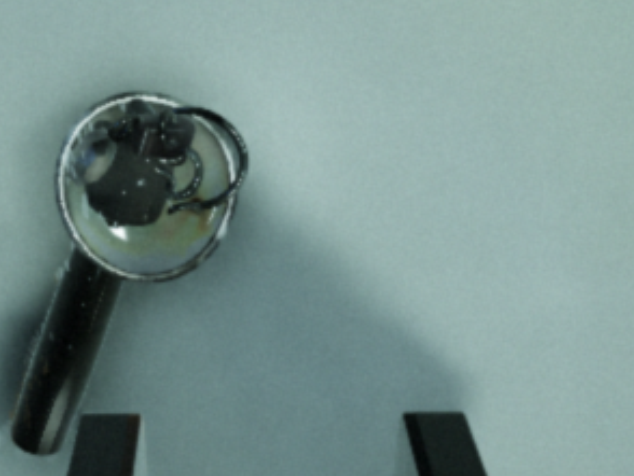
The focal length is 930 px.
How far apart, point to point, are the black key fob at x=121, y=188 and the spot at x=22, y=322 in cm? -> 4.2 cm
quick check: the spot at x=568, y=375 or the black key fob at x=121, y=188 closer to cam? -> the black key fob at x=121, y=188
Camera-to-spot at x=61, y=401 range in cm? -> 16.8 cm
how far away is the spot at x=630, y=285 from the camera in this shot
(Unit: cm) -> 17.8 cm
